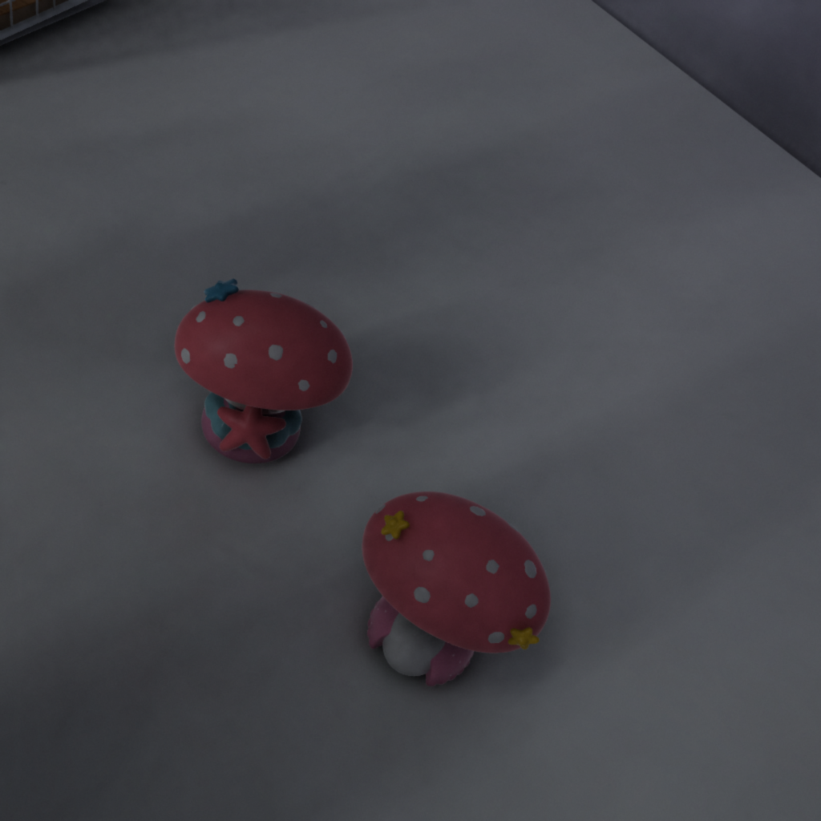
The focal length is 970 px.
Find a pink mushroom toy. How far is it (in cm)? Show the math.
Location: (428, 560)
Opposite edges: (380, 591), (548, 580)
Span in pixels = √((548 - 380)² + (591 - 580)²) = 168 px
Real span ≈ 4.4 cm
Depth = focal length × real span / span in pixels = 970 × 4.4 / 168 = 25.4 cm
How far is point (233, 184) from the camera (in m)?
0.409
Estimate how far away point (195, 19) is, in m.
0.486
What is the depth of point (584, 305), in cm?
41.4
